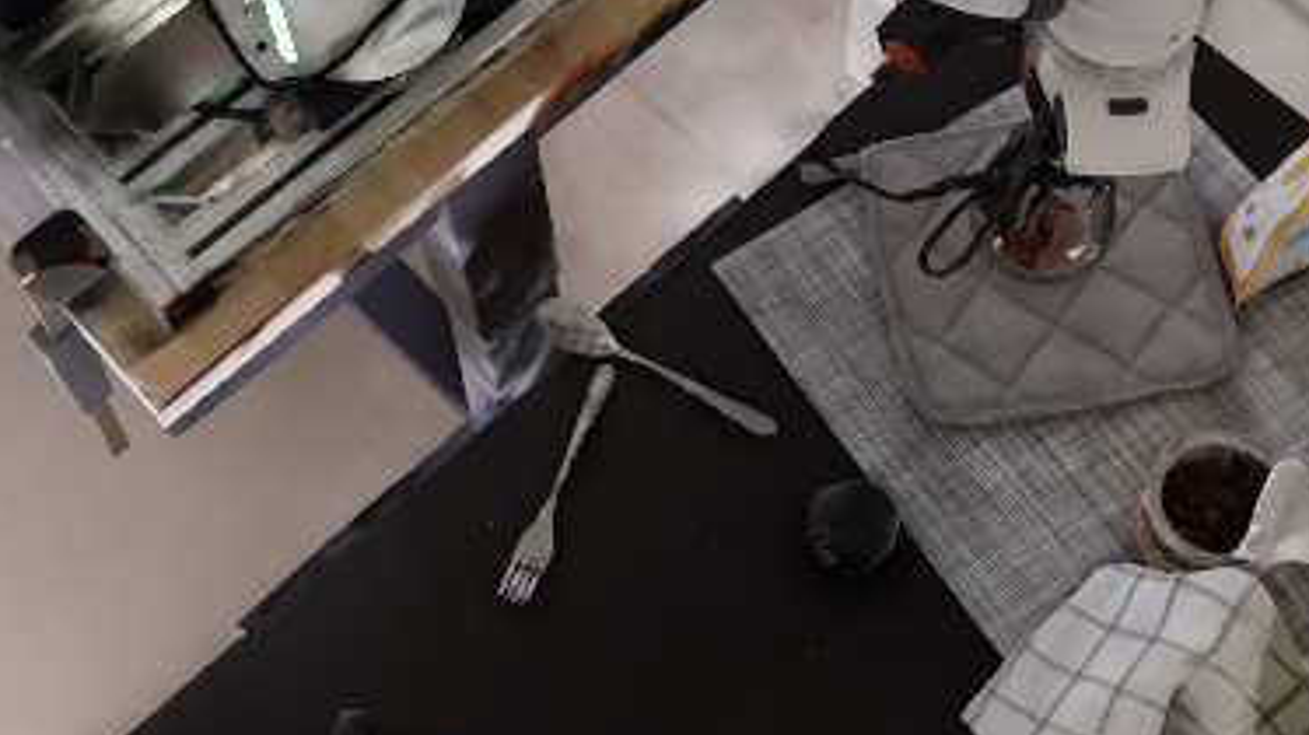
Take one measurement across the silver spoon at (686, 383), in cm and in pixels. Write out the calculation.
Actual size: about 17.4 cm
Opposite edges: (536, 308), (776, 428)
Apparent size = sqrt((776 - 536)^2 + (428 - 308)^2) = 268 px
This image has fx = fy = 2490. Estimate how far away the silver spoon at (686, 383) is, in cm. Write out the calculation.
Distance = focal length * actual size / apparent size = 2490 * 17.4 / 268 = 161.7 cm
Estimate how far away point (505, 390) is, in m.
2.127
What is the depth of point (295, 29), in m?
1.652
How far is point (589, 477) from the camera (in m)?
1.595
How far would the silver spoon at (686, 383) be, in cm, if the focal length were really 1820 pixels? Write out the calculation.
Distance = focal length * actual size / apparent size = 1820 * 17.4 / 268 = 118.2 cm
